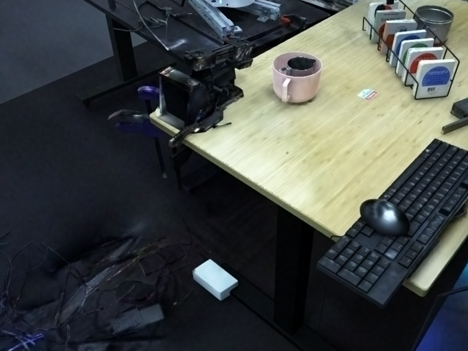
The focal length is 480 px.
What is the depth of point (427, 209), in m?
0.86
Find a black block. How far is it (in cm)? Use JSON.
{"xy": [460, 110], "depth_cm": 117.9}
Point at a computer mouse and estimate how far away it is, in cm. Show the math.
Position in the image: (374, 211)
Endpoints: (360, 205), (409, 229)
Apparent span = √((409 − 360)² + (229 − 205)²) = 55 px
True span ≈ 9.3 cm
Distance = focal length × true span / apparent span = 480 × 9.3 / 55 = 81.2 cm
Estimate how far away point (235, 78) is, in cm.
124.3
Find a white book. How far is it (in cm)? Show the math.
Position in the image: (441, 72)
Endpoints: (415, 79), (450, 78)
Apparent span = √((450 − 415)² + (79 − 78)²) = 35 px
True span ≈ 9.2 cm
Distance = focal length × true span / apparent span = 480 × 9.2 / 35 = 126.2 cm
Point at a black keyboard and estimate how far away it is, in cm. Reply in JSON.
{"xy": [447, 175], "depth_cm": 92.8}
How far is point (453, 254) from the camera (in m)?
0.88
